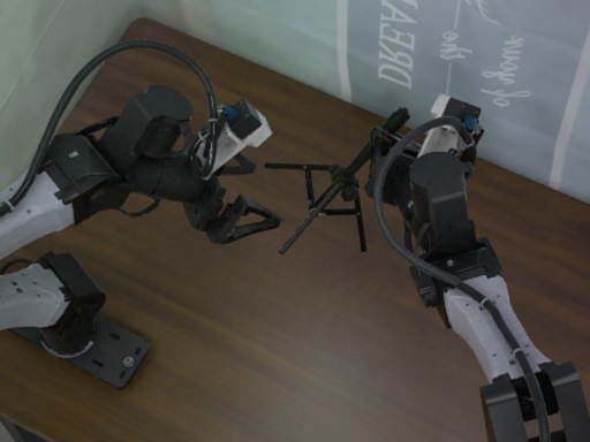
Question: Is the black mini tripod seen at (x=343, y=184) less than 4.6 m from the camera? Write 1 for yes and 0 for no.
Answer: 1

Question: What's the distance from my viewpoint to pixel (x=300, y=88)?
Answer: 2.16 m

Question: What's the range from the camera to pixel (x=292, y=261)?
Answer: 2.06 m

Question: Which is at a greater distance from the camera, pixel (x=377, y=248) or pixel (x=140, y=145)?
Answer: pixel (x=377, y=248)

